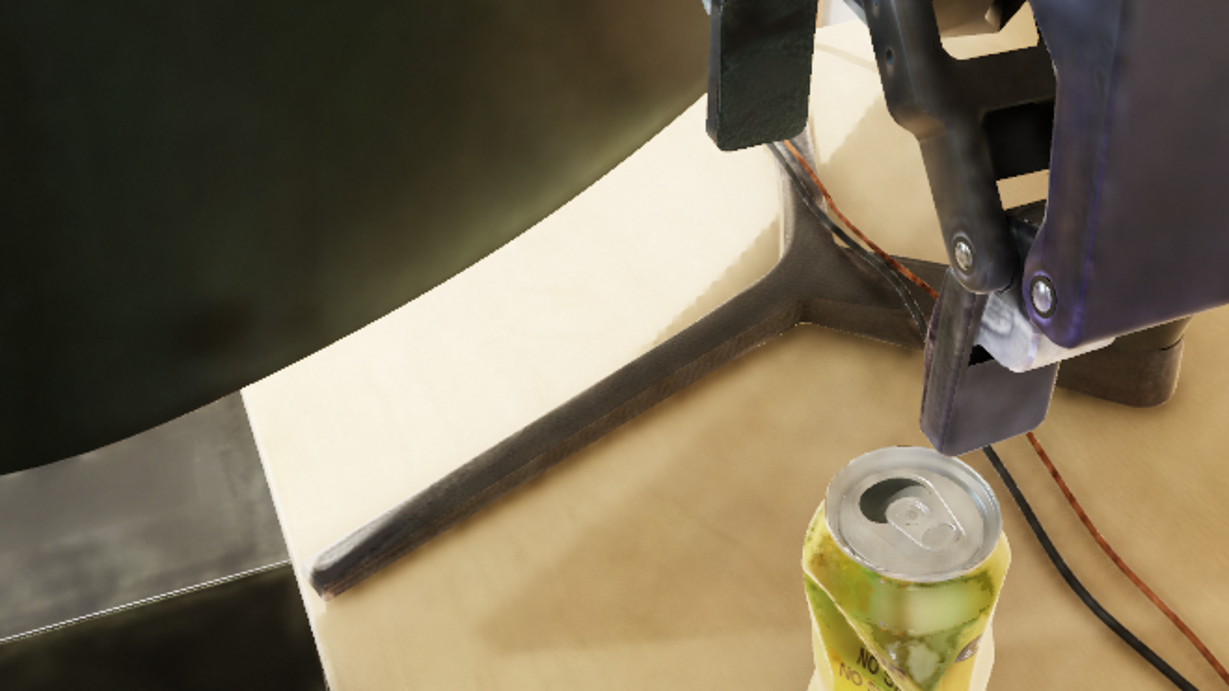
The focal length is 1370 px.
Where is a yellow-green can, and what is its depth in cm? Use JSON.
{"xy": [920, 520], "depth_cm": 41.9}
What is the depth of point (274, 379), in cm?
64.3
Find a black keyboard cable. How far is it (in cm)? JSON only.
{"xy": [1088, 600], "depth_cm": 53.4}
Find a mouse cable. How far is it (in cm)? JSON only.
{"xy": [1196, 643], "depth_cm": 51.5}
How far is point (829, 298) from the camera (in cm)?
66.8
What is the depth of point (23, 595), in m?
0.92
